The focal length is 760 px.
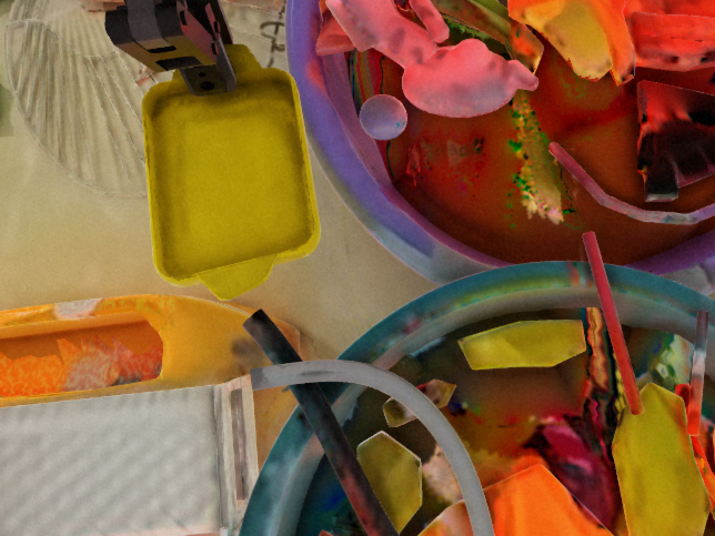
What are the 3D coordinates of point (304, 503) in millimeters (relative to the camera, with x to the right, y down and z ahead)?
(-30, 138, 462)

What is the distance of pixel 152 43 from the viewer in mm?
274

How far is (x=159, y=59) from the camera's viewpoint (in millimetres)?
296

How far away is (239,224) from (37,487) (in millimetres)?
186

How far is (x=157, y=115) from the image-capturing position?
376mm

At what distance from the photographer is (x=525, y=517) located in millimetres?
428

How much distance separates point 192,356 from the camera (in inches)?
19.07

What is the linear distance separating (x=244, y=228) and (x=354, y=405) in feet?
0.50

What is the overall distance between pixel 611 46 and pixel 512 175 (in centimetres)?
9.7

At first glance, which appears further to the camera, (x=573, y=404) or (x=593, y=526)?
(x=573, y=404)

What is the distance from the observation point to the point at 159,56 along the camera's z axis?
291 millimetres

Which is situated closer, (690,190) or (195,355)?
(690,190)

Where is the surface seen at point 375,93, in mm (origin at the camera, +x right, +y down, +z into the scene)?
(11, -104, 449)

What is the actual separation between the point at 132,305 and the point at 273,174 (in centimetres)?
16.3

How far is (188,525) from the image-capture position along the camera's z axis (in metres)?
0.42

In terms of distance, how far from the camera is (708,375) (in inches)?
18.24

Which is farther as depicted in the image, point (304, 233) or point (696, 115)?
point (696, 115)

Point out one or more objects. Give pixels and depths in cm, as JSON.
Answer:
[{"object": "white toy bed", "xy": [200, 465], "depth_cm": 42.2}, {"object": "dark angular slab", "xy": [710, 140], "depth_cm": 41.6}, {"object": "yellow rectangular tray", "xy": [242, 158], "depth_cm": 36.6}, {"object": "pink toy", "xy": [466, 68], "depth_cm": 39.1}]
